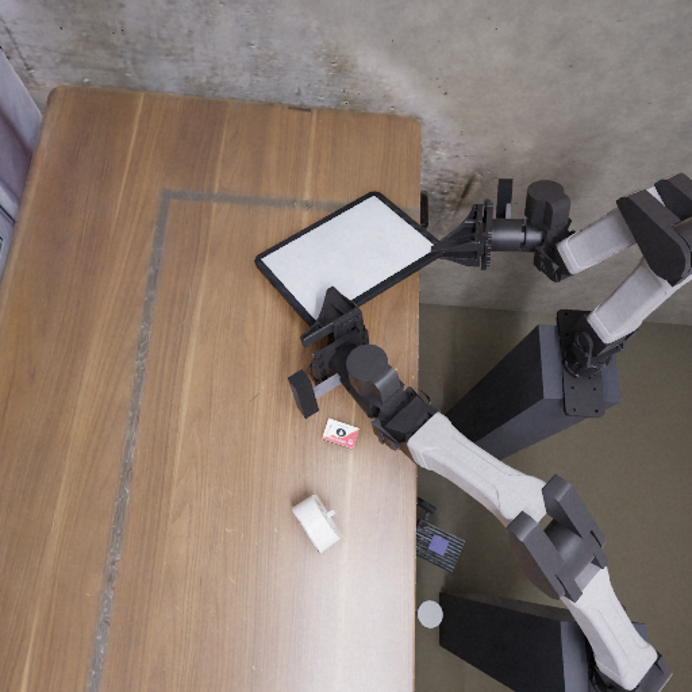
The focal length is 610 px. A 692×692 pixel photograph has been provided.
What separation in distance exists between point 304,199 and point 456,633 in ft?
3.751

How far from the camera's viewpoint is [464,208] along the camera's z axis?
1545mm

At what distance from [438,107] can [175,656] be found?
108.0 centimetres

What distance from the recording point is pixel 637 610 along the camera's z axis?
180.1 centimetres

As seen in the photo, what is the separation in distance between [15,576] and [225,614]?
0.319 m

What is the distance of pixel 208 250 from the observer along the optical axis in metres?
1.119

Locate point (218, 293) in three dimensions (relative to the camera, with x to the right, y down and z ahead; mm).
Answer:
(-228, -93, 1092)

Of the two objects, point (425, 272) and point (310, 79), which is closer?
point (310, 79)

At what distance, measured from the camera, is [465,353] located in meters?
2.024

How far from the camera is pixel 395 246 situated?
1.079m

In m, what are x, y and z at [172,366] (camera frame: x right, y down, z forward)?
(-0.296, 0.036, 1.042)

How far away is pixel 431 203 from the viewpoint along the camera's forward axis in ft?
5.023

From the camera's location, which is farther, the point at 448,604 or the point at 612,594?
the point at 448,604

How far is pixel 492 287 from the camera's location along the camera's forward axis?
1.936 metres

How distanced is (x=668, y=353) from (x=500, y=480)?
1.634 meters

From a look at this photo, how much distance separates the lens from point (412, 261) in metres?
1.052

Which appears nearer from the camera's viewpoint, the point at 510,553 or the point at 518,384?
the point at 518,384
